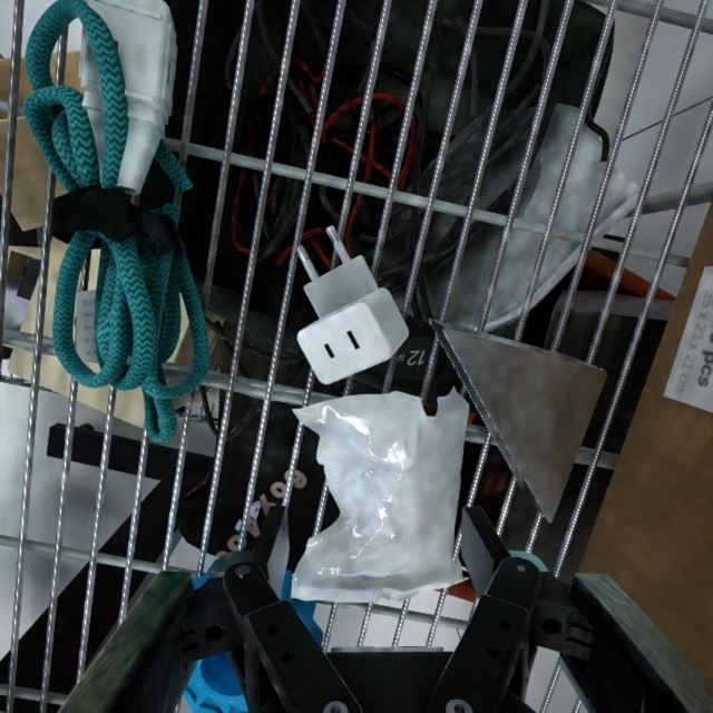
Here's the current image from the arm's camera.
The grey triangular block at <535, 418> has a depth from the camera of 194 millimeters.
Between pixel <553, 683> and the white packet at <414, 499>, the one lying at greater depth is pixel <553, 683>.
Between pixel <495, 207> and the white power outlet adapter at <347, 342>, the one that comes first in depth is the white power outlet adapter at <347, 342>.
